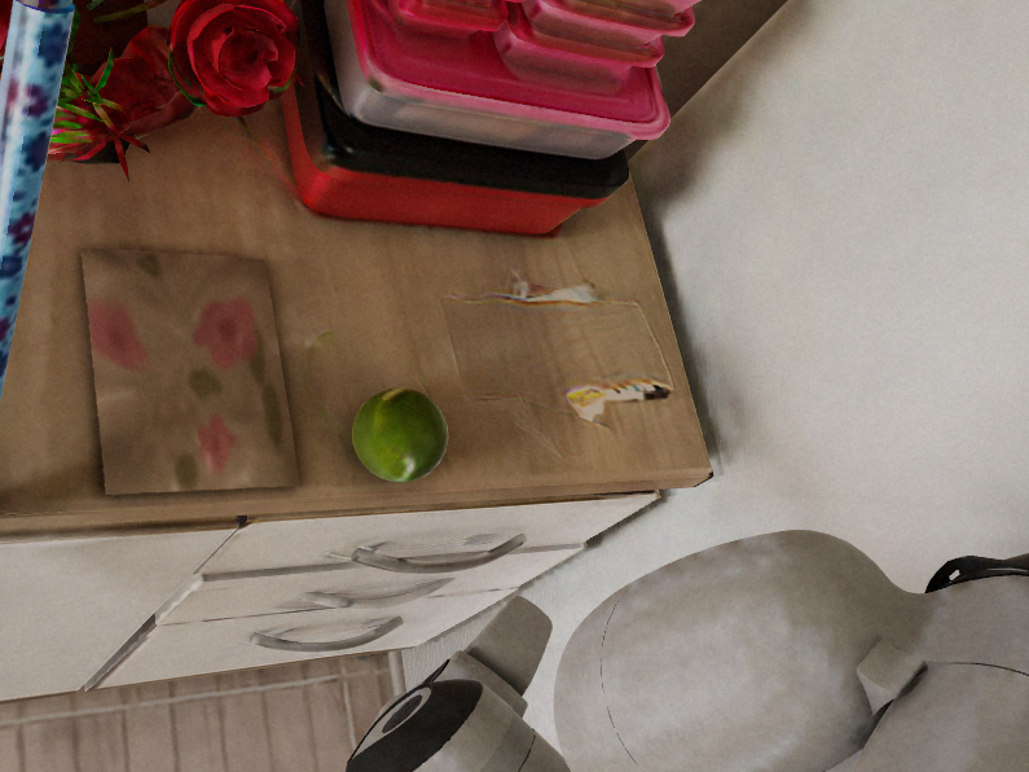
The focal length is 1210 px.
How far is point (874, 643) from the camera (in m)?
0.471
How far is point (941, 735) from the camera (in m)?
0.423
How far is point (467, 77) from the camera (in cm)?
88.6
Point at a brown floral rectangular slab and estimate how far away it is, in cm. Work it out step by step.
Position in the image: (154, 320)
Endpoints: (94, 376), (280, 358)
Span in pixels = √((280 - 94)² + (376 - 358)²) = 187 px
Physical span ≈ 12.9 cm
Distance from the camera = focal length · physical span / span in pixels = 1210 · 12.9 / 187 = 83.5 cm
